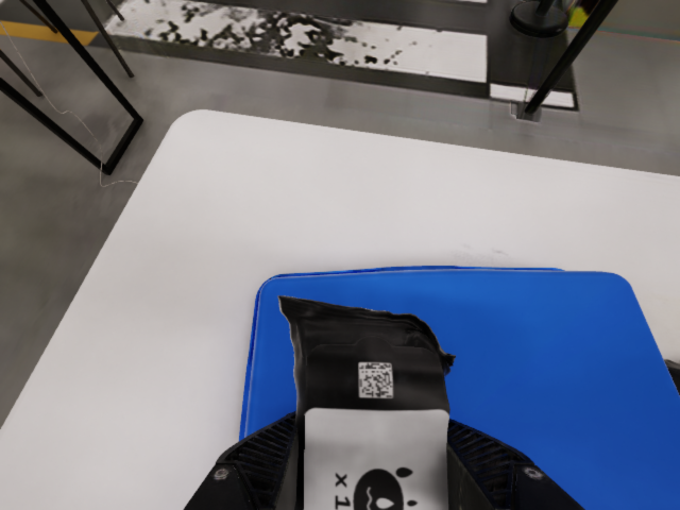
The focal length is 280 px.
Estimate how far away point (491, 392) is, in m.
0.172
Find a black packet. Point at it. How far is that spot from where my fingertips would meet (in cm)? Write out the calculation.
Where the fingertips would meet: at (363, 432), depth ≈ 13.5 cm
Black packet: at (391, 455), depth ≈ 10.2 cm
Forward = object depth - fingertip depth = 10.2 - 13.5 = -3.3 cm
Right of the fingertips ≈ 0.8 cm
Down from the fingertips ≈ -1.3 cm
Straight-line distance = √(forward² + right² + down²) = √((-3.3)² + 0.8² + (-1.3)²) = 3.6 cm
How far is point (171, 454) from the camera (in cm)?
23.0
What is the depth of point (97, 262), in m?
0.295
